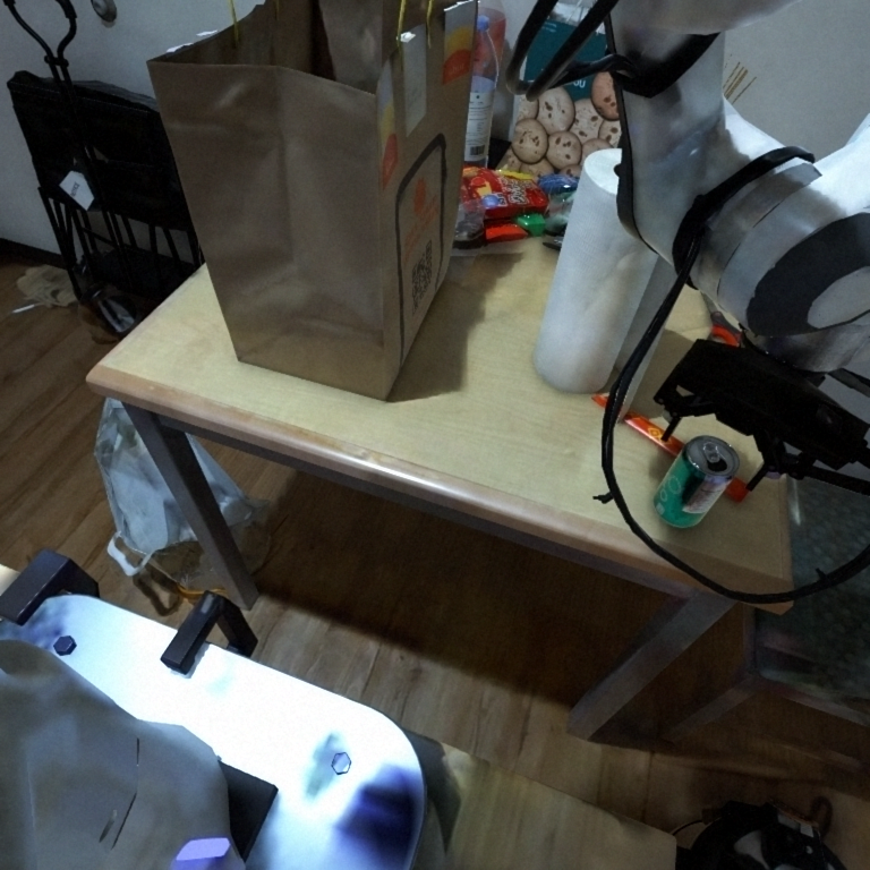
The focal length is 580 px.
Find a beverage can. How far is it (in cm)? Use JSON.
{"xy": [707, 475], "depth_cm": 58.5}
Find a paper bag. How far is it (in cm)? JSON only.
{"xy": [344, 228], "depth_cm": 58.3}
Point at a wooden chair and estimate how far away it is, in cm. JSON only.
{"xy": [735, 688], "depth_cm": 95.2}
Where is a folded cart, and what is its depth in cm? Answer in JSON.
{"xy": [71, 127], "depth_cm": 132.9}
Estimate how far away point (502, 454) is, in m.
0.717
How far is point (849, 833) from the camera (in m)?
1.133
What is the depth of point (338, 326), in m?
0.680
